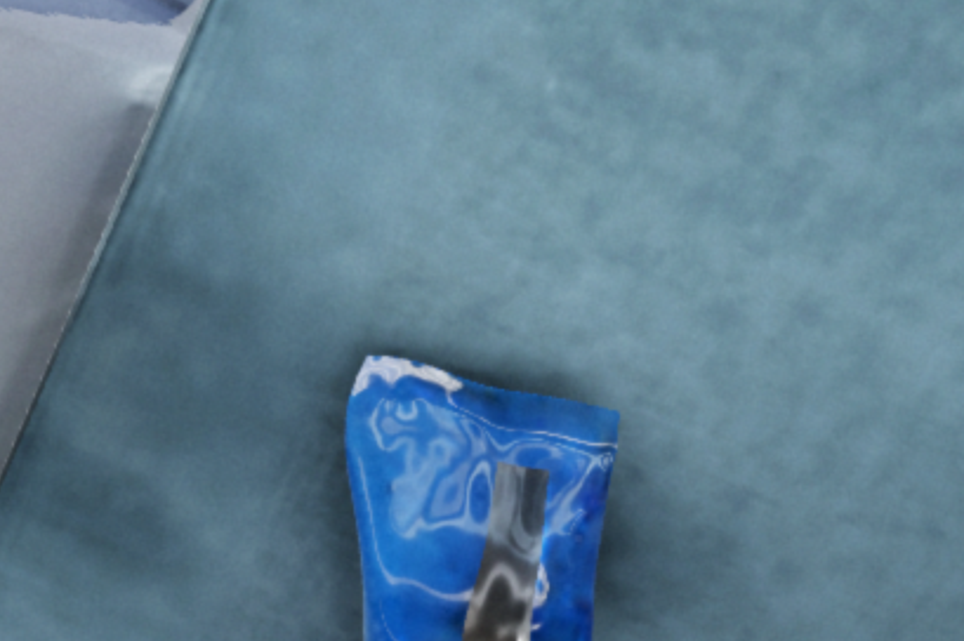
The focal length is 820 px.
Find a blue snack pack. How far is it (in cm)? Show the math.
Position in the image: (486, 543)
Edge pixels: (363, 617), (593, 621)
Span in pixels = √((593 − 363)² + (621 − 617)²) = 230 px
Actual span ≈ 4.8 cm
Distance = focal length × actual span / span in pixels = 820 × 4.8 / 230 = 17.1 cm
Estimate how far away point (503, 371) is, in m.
0.20
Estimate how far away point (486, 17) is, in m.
0.18
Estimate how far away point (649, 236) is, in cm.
19.1
